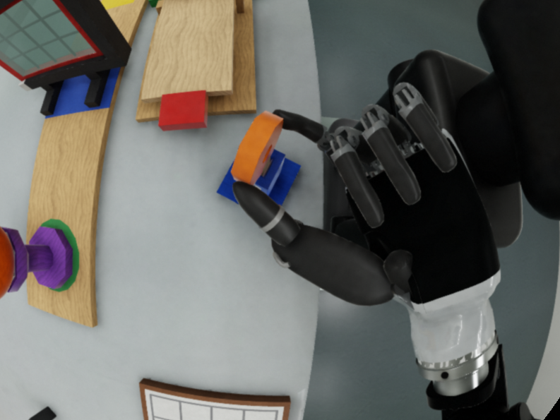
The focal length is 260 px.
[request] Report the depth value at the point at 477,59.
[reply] 1101 mm
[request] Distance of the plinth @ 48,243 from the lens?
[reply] 183 mm
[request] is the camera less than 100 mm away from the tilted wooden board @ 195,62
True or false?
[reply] false
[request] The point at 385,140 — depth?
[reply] 107 mm
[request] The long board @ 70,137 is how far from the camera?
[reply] 207 mm
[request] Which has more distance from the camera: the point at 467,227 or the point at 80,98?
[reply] the point at 80,98
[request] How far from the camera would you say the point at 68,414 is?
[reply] 179 mm
